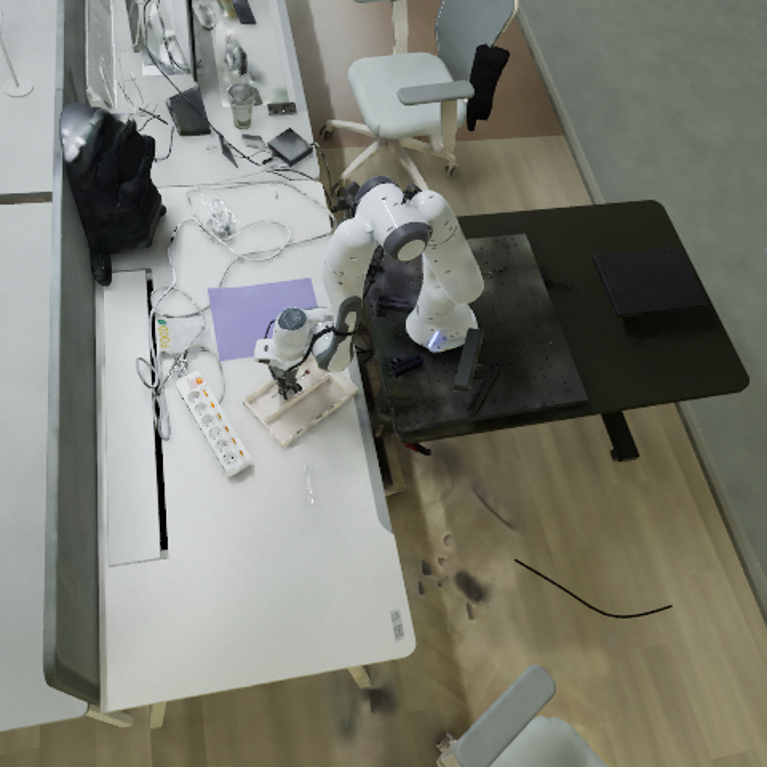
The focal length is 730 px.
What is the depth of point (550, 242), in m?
2.54
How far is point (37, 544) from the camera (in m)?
1.85
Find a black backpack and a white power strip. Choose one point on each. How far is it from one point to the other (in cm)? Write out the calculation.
Black backpack: at (123, 198), depth ≈ 203.7 cm
White power strip: at (219, 445), depth ≈ 201.4 cm
Gap across the image ≈ 74.1 cm
Depth gap = 203.7 − 201.4 = 2.3 cm
Straight-line distance = √(gap across the image² + depth gap²) = √(74.1² + 2.3²) = 74.1 cm
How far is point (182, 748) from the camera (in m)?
2.31
